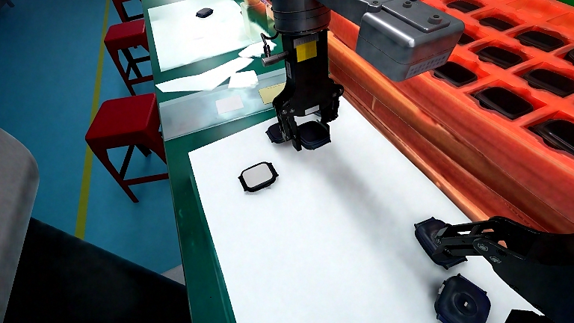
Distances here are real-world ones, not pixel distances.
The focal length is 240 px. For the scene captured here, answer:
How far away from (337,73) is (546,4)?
34.5 centimetres

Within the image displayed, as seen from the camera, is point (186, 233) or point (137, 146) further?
point (137, 146)

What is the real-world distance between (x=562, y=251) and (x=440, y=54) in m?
0.128

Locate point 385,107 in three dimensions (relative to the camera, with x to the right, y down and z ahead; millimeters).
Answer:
(158, -87, 381)

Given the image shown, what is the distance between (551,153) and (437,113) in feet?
0.372

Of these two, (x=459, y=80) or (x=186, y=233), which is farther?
(x=186, y=233)

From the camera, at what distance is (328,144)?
40.7 cm

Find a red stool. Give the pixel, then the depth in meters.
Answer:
(133, 116), 0.981 meters

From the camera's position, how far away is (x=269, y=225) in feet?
1.074

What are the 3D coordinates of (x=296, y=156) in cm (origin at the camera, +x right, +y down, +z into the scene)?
(1.6, -0.8, 39.7)

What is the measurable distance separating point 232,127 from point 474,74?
377 millimetres

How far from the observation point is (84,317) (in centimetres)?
18.1

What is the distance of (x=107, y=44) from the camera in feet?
4.832

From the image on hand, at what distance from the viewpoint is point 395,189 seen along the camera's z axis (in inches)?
13.55

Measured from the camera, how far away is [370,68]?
1.226ft

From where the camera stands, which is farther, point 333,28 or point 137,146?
point 137,146

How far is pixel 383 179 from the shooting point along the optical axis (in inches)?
14.04

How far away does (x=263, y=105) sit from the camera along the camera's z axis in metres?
0.481

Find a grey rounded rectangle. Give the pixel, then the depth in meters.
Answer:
[255,173], 0.364 meters
